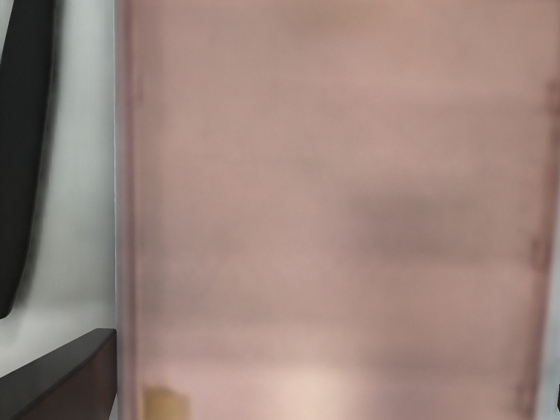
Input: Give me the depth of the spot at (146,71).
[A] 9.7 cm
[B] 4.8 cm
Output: A
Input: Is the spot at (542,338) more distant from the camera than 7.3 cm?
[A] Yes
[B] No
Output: A
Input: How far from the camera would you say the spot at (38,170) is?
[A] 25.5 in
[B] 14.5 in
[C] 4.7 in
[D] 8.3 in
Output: C
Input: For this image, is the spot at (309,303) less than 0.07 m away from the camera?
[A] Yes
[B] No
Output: B
